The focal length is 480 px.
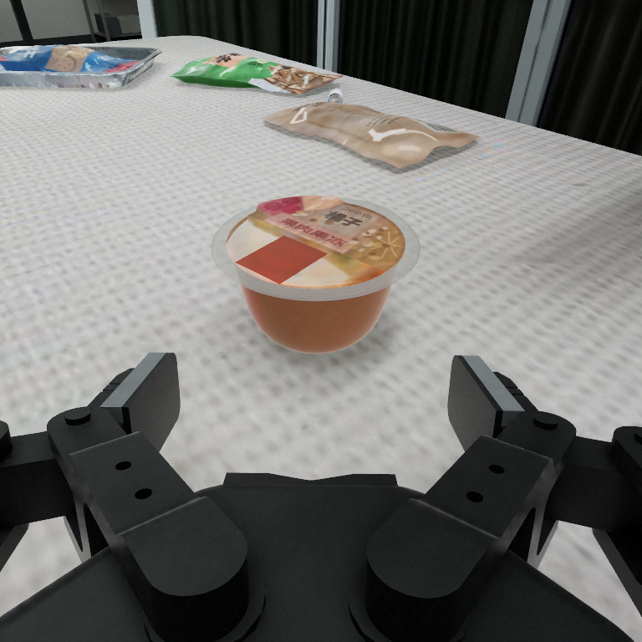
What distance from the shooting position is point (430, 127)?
0.423m

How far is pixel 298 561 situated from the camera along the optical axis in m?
0.068

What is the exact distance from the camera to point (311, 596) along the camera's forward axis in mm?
62

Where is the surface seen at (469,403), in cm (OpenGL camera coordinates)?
(4.0, -2.2, -12.9)

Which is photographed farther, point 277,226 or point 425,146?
point 425,146

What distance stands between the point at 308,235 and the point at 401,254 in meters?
0.041

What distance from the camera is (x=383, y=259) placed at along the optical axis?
191 mm

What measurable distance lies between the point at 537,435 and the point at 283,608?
63 mm

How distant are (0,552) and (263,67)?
0.619 meters

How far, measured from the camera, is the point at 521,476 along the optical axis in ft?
0.252

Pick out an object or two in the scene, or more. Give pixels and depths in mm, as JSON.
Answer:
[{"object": "green snack bag", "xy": [191, 73], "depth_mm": 603}, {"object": "silver metal tray", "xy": [125, 78], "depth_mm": 600}, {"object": "brown drink pouch", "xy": [353, 132], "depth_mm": 428}]

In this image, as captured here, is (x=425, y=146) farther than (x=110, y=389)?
Yes

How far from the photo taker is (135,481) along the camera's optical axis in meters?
0.075

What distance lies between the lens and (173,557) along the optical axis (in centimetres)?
5.7

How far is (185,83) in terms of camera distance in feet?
2.039

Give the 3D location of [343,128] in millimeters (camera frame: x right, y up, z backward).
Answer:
(20, 175, -437)

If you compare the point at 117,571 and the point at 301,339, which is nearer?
the point at 117,571
